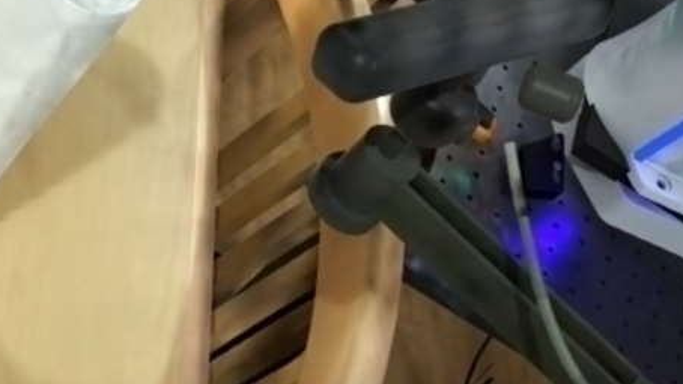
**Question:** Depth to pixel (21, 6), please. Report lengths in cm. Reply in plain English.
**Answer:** Depth: 88 centimeters.

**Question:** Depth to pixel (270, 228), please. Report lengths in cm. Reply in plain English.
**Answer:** Depth: 126 centimeters.

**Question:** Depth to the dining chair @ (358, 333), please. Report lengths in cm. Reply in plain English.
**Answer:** Depth: 110 centimeters.

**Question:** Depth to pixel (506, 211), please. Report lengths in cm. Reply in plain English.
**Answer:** Depth: 132 centimeters.

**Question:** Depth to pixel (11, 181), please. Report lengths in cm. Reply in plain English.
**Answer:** Depth: 115 centimeters.

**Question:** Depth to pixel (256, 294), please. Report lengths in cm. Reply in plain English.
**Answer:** Depth: 124 centimeters.

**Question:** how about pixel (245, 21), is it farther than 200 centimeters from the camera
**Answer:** No

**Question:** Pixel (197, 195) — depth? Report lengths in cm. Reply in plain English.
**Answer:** Around 123 centimeters.

